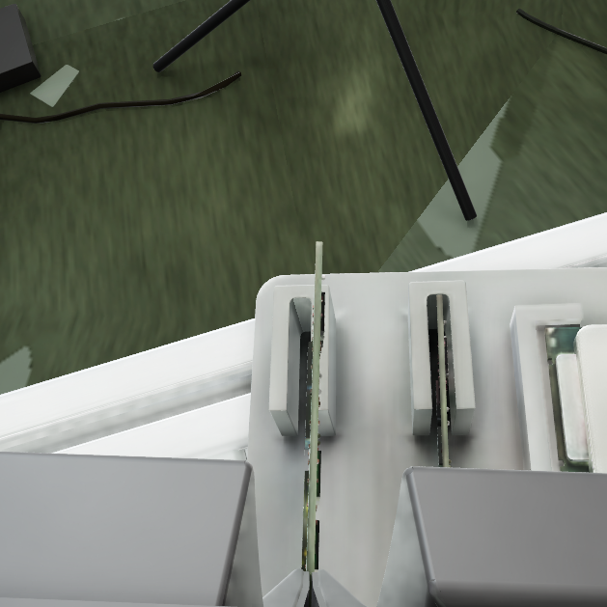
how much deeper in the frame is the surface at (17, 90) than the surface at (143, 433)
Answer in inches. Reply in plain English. Depth-wise, the surface at (17, 90) exceeds the surface at (143, 433) by 45.4 inches.
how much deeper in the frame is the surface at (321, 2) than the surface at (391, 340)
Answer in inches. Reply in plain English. Depth-wise, the surface at (321, 2) exceeds the surface at (391, 340) by 45.7 inches.
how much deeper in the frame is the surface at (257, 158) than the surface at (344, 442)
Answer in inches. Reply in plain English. Depth-wise, the surface at (257, 158) exceeds the surface at (344, 442) by 41.5 inches.
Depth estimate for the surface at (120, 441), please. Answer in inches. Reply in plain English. Looking through the camera, the surface at (120, 441) is about 9.6 inches away.
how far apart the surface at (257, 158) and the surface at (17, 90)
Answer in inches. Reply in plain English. In the real scene, the surface at (257, 158) and the surface at (17, 90) are separated by 17.7 inches, point to point.
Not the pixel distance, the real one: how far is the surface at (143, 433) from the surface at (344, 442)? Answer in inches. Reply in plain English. The Euclidean distance from the surface at (143, 433) to the surface at (344, 442) measures 2.3 inches.
